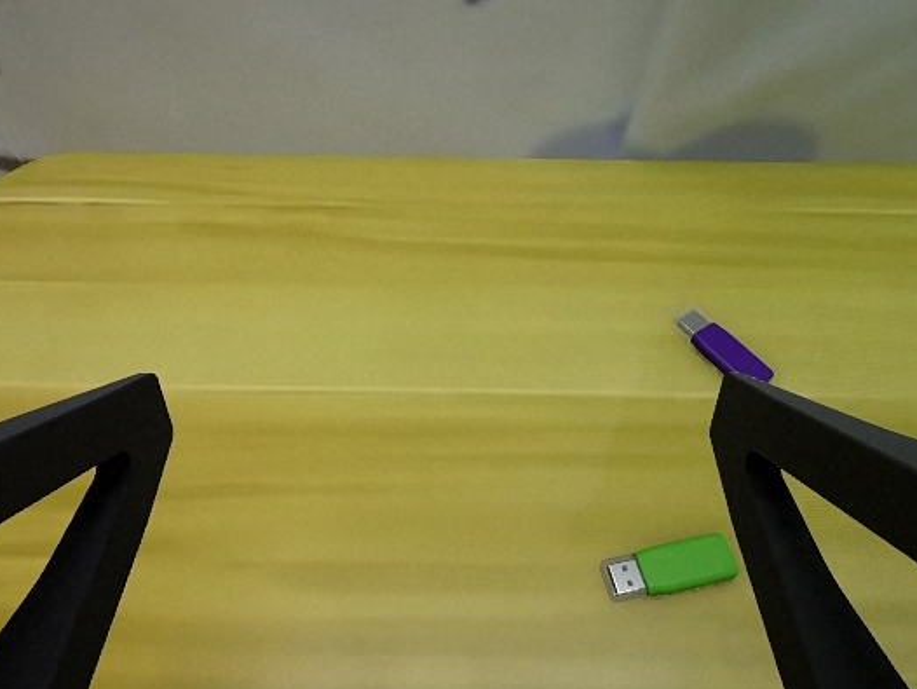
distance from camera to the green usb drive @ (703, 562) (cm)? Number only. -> 25.8
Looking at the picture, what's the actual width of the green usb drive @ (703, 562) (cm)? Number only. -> 1.9
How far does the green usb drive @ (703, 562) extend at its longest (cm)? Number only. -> 3.9
